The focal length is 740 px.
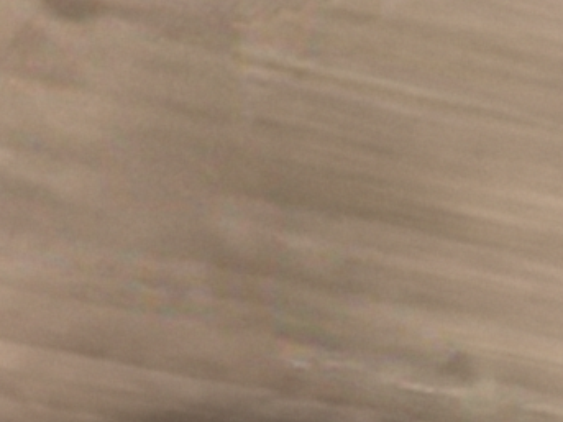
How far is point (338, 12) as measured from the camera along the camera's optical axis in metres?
0.160

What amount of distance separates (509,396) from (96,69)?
5.22 inches

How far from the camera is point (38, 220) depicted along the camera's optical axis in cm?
17.6

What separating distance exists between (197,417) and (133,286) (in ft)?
0.139

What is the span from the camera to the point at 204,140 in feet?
0.556

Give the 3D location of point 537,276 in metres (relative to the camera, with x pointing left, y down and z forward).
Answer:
(-0.063, 0.016, 0.182)

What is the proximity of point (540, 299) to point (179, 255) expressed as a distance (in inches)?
3.55

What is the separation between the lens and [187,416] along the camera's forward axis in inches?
7.74

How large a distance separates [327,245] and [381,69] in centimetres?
4.3

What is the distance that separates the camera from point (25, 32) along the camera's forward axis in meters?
0.161

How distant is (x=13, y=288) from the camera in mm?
183

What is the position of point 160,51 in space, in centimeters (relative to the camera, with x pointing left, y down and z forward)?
(2.6, -3.4, 16.2)

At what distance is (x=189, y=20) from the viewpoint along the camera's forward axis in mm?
160

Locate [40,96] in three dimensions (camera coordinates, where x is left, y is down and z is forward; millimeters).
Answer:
(53, -25, 166)

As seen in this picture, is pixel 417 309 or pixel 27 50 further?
pixel 417 309

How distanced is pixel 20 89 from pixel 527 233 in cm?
12.1

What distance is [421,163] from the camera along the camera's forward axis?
171 millimetres

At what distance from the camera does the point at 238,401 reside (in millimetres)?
195

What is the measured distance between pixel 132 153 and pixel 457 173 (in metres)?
0.075
